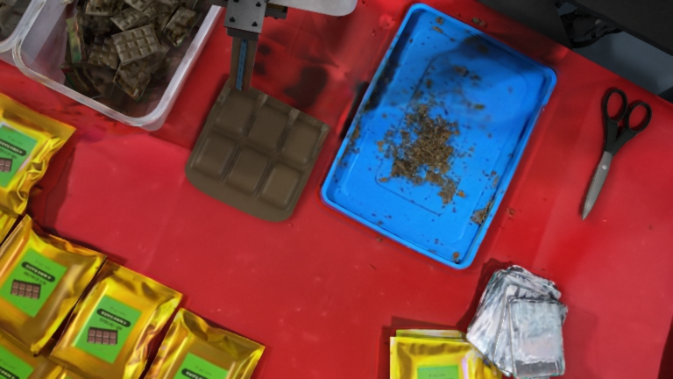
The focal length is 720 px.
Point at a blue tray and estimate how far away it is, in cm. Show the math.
Location: (504, 88)
Edges: (389, 238), (487, 34)
Size in the image = sqrt((487 - 389)**2 + (238 - 34)**2) = 226 px
Real size ~ 23.1 cm
Depth = focal length * real size / size in the image = 720 * 23.1 / 226 = 73.6 cm
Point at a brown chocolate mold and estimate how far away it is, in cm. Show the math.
Location: (239, 137)
Edges: (203, 128), (308, 178)
Size in the image = sqrt((308 - 203)**2 + (178 - 128)**2) = 116 px
Real size ~ 11.0 cm
Depth = focal length * real size / size in the image = 720 * 11.0 / 116 = 68.3 cm
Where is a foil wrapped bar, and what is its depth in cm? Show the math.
Location: (483, 328)
Edges: (478, 350), (500, 278)
Size in the image = sqrt((500 - 478)**2 + (350 - 278)**2) = 75 px
Real size ~ 7.1 cm
Depth = focal length * real size / size in the image = 720 * 7.1 / 75 = 68.2 cm
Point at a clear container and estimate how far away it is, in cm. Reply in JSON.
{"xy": [31, 57], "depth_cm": 62.5}
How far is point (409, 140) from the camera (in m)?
0.71
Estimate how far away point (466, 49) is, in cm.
73.1
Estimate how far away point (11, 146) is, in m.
0.66
